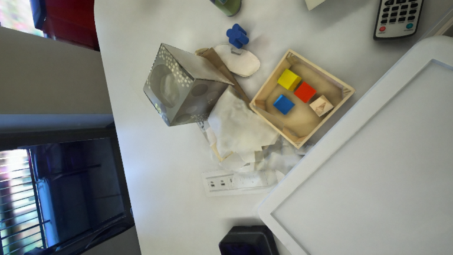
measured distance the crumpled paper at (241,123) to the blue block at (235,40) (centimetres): 19.2
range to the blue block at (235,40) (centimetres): 39.2
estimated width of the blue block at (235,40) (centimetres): 5.2
